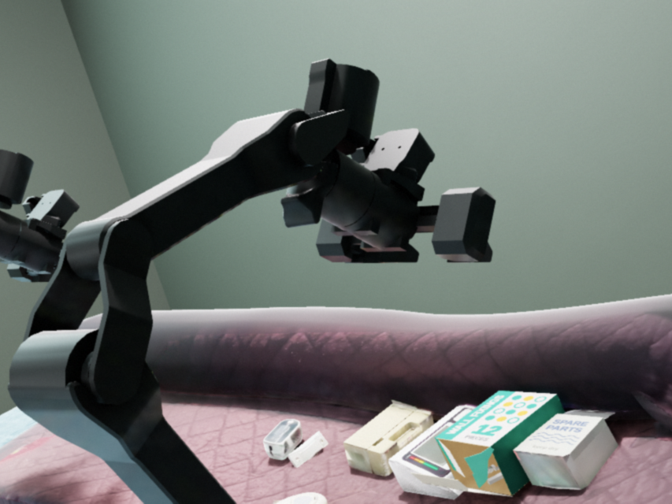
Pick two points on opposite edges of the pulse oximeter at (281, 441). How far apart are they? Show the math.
Actual size: about 5.9 cm
Edges: (267, 455), (300, 423)
Apparent size = sqrt((300 - 267)^2 + (455 - 423)^2) = 46 px
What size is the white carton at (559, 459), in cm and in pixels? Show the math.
Actual size: about 10.1 cm
Edges: (531, 482), (606, 422)
Apparent size = sqrt((606 - 531)^2 + (482 - 422)^2) = 96 px
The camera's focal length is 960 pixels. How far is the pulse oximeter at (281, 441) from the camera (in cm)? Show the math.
Distance = focal length * actual size / apparent size = 960 * 5.9 / 46 = 123.1 cm
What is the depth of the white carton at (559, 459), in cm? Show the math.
Distance = focal length * actual size / apparent size = 960 * 10.1 / 96 = 101.0 cm
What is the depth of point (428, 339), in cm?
121.9
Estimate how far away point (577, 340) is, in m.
1.06
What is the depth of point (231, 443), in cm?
133.3
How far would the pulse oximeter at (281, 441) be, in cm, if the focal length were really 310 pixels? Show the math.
Distance = focal length * actual size / apparent size = 310 * 5.9 / 46 = 39.8 cm
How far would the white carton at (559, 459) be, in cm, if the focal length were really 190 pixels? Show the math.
Distance = focal length * actual size / apparent size = 190 * 10.1 / 96 = 20.0 cm
